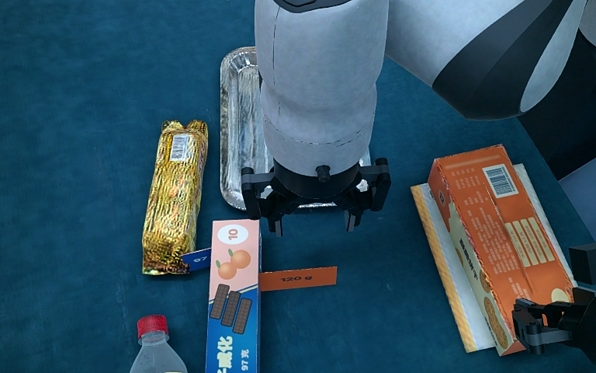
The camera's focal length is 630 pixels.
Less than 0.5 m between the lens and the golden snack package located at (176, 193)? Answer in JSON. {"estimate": false}
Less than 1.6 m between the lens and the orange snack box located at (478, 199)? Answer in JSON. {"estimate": true}
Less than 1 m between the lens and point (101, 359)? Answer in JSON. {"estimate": true}
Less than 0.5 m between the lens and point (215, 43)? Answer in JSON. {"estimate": false}
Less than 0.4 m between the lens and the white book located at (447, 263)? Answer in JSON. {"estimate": false}
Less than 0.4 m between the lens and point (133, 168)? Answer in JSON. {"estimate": false}
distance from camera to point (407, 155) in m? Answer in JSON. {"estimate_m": 0.802}
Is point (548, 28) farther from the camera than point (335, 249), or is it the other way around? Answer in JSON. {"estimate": "point (335, 249)"}
